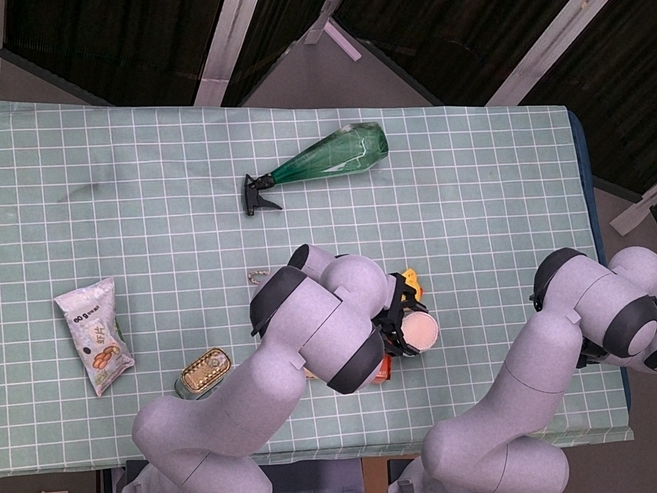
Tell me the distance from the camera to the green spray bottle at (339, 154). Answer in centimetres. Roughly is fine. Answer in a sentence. The depth is 270 cm.
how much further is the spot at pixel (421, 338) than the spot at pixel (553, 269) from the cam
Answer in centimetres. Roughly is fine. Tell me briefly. Just about 42 cm.
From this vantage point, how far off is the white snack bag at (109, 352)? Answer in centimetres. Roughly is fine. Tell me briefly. Looks like 251 cm.
